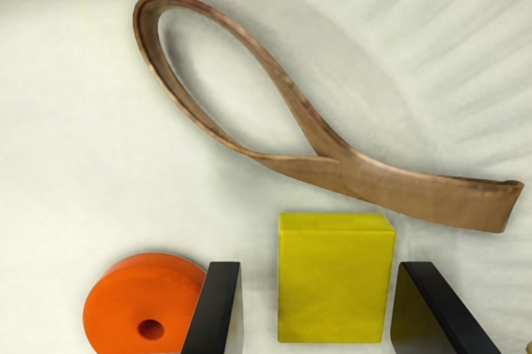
jaw tip to the spot at column 283, row 27 distance: 6.0 centimeters
jaw tip to the spot at column 16, row 291 distance: 8.5 centimeters
